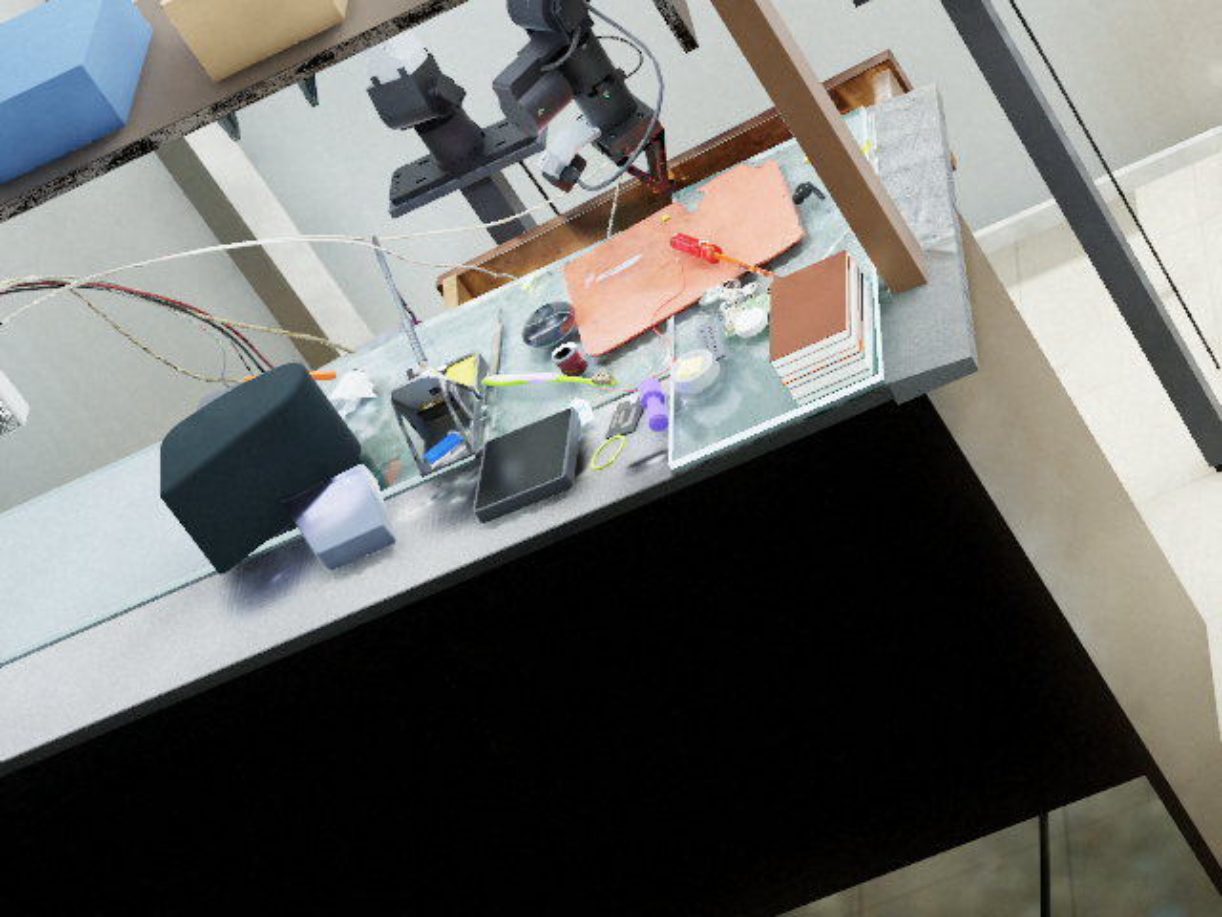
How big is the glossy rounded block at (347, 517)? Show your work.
Actual size ≈ 9.3 cm
Edges: (305, 539), (383, 500)
Size in pixels = √((383 − 305)² + (539 − 500)²) = 87 px
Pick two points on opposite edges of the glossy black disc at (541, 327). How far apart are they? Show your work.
Actual size ≈ 6.5 cm
Edges: (522, 337), (576, 311)
Size in pixels = √((576 − 522)² + (337 − 311)²) = 60 px
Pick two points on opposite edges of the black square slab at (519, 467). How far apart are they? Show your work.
Actual size ≈ 11.6 cm
Edges: (477, 485), (578, 444)
Size in pixels = √((578 − 477)² + (485 − 444)²) = 109 px
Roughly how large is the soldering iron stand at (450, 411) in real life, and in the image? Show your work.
Actual size ≈ 11.1 cm
Edges: (432, 366), (469, 458)
Size in pixels = √((469 − 432)² + (458 − 366)²) = 99 px
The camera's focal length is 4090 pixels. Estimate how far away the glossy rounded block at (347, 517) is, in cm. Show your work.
Distance = focal length × actual size ÷ size in pixels = 4090 × 9.3 ÷ 87 = 437.2 cm
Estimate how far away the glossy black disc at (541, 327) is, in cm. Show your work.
Distance = focal length × actual size ÷ size in pixels = 4090 × 6.5 ÷ 60 = 443.1 cm
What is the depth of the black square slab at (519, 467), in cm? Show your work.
Distance = focal length × actual size ÷ size in pixels = 4090 × 11.6 ÷ 109 = 435.3 cm
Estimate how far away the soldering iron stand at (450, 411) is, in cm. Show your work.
Distance = focal length × actual size ÷ size in pixels = 4090 × 11.1 ÷ 99 = 458.6 cm
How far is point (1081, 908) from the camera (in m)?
4.619
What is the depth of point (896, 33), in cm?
551.6
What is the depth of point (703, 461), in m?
4.153
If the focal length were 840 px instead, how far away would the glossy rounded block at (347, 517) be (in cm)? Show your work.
Distance = focal length × actual size ÷ size in pixels = 840 × 9.3 ÷ 87 = 89.8 cm
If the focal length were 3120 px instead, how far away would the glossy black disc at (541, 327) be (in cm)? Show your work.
Distance = focal length × actual size ÷ size in pixels = 3120 × 6.5 ÷ 60 = 338.0 cm
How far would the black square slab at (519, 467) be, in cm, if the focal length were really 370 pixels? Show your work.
Distance = focal length × actual size ÷ size in pixels = 370 × 11.6 ÷ 109 = 39.4 cm
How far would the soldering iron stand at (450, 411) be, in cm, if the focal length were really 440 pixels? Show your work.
Distance = focal length × actual size ÷ size in pixels = 440 × 11.1 ÷ 99 = 49.3 cm
